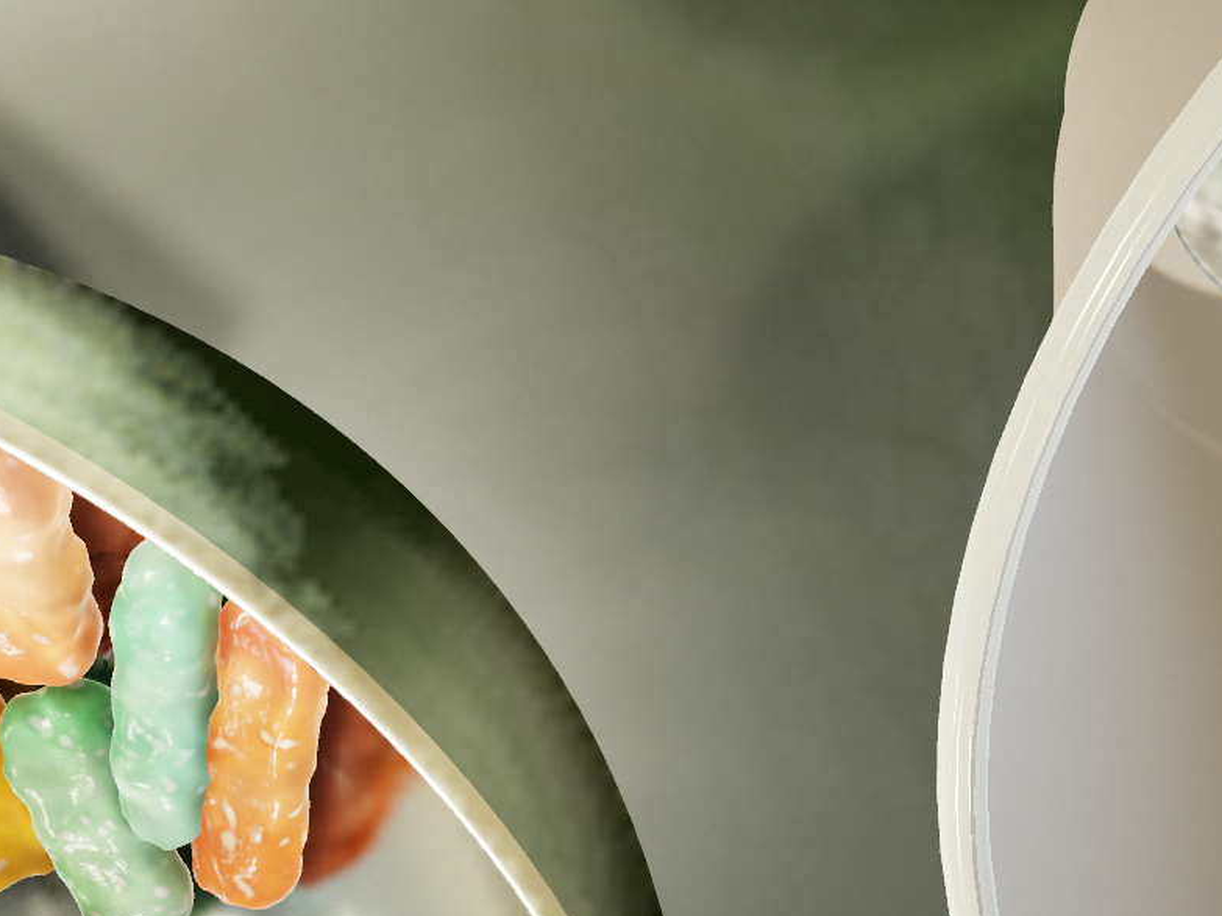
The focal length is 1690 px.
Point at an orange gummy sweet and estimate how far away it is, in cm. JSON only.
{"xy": [255, 851], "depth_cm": 15.3}
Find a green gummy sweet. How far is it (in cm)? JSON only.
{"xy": [77, 801], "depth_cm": 15.6}
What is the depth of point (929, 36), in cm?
22.5
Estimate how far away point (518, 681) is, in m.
0.097
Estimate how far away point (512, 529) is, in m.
0.263
